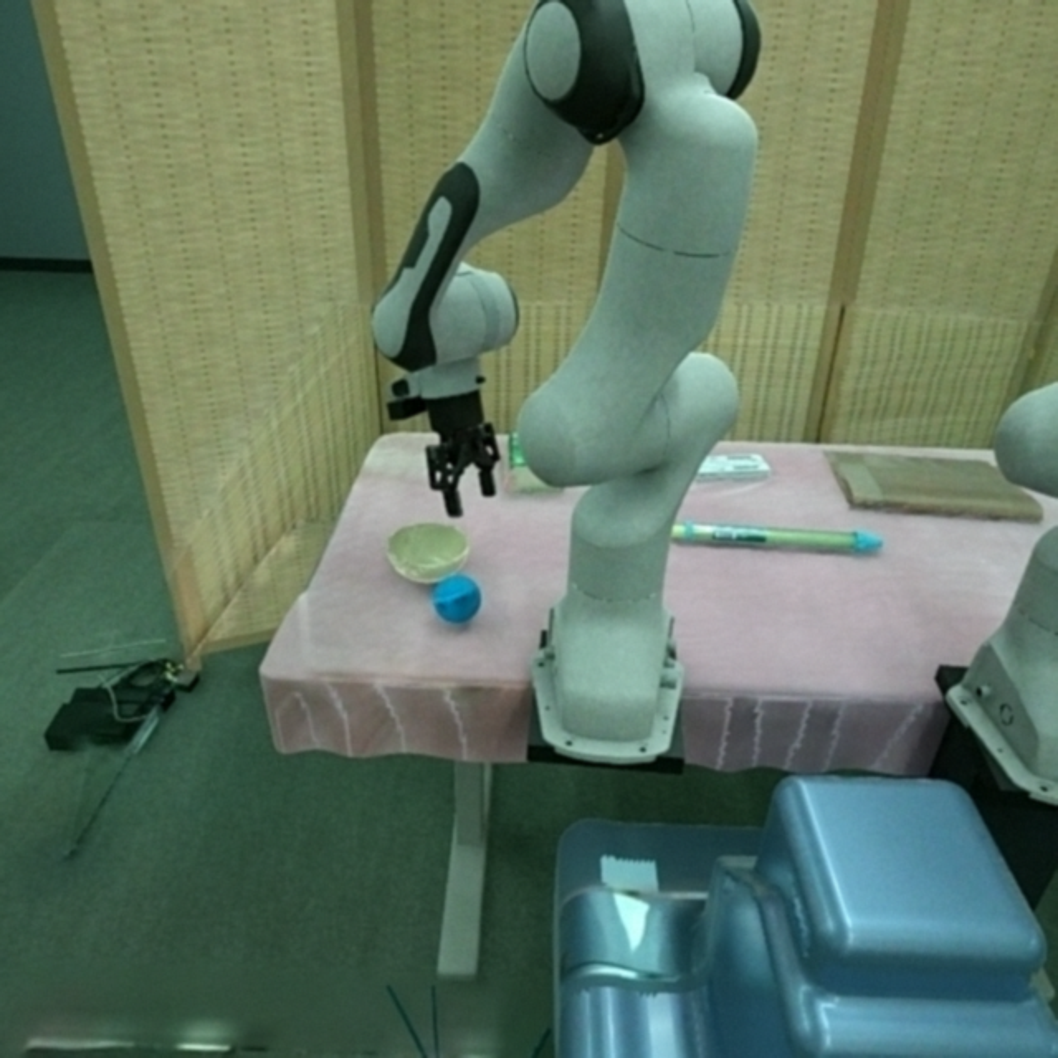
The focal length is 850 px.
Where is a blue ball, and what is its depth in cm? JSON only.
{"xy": [450, 600], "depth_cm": 111.2}
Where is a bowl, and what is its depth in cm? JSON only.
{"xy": [414, 554], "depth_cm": 126.1}
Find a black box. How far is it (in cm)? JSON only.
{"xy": [85, 736], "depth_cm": 189.0}
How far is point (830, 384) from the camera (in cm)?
192.3
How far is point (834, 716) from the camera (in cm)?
106.3
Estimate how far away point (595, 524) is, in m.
0.899
